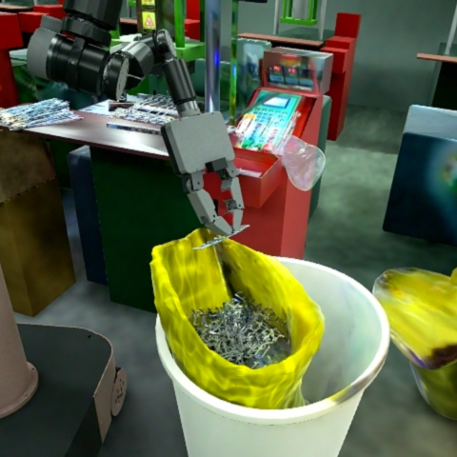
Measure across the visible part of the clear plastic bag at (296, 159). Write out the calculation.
Physical span ≈ 10.6 cm
Edge pixels: (285, 167), (317, 147)
Span in pixels = √((317 - 285)² + (167 - 147)²) = 38 px
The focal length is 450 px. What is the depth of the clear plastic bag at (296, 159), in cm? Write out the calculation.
Depth = focal length · physical span / span in pixels = 450 · 10.6 / 38 = 125.5 cm
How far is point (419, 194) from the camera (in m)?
2.373
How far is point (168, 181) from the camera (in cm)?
148.0
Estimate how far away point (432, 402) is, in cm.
143.9
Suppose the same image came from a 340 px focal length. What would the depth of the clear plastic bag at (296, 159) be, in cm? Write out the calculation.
Depth = focal length · physical span / span in pixels = 340 · 10.6 / 38 = 94.8 cm
